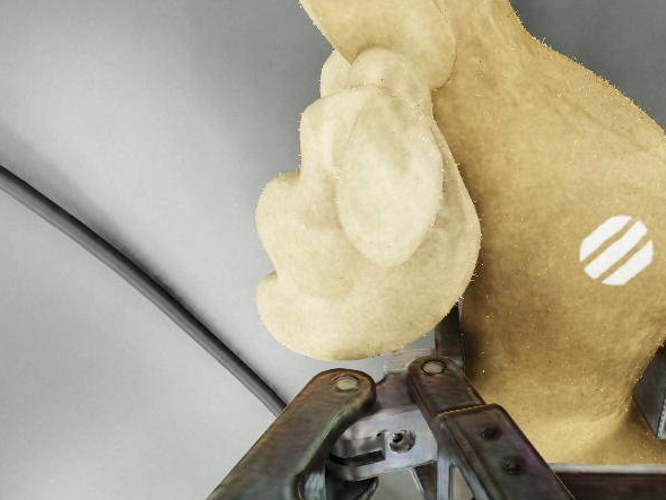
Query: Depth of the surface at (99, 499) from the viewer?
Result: Around 28.9 cm
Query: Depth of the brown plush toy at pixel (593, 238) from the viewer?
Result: Around 11.1 cm
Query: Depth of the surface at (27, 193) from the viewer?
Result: Around 21.5 cm
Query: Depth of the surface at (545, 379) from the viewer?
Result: Around 12.9 cm
